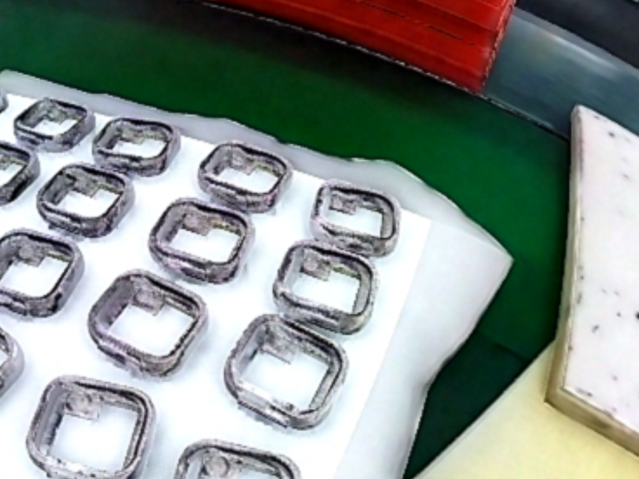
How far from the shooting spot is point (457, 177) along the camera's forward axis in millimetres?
424

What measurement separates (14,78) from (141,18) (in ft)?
0.69

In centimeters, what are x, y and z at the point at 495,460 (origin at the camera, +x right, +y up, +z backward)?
(10.0, -11.2, -26.1)

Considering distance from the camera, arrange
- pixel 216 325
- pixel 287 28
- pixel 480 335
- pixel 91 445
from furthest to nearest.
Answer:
pixel 287 28 → pixel 480 335 → pixel 216 325 → pixel 91 445

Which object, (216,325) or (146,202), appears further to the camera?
(146,202)

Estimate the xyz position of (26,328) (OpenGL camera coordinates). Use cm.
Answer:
(-13.4, -3.9, -21.7)

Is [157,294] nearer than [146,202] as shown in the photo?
Yes

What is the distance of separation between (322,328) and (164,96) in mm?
274

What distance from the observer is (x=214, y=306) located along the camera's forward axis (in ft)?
0.81

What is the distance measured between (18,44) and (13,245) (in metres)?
0.35

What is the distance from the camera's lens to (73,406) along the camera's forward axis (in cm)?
19.5

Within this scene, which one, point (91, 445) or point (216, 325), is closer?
point (91, 445)

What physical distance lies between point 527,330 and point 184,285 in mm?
220

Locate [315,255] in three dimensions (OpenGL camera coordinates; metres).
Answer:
(-0.002, -0.008, -0.275)

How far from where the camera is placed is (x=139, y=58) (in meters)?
0.47

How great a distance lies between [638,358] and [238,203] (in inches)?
10.76

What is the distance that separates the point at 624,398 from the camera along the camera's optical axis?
28.4 cm

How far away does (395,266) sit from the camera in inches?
11.37

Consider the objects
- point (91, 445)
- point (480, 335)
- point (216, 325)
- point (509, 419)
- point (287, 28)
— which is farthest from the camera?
point (287, 28)

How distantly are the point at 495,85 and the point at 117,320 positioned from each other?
47.7cm

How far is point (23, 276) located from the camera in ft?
0.78

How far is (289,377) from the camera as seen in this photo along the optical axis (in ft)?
0.76

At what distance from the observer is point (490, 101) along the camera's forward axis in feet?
1.72
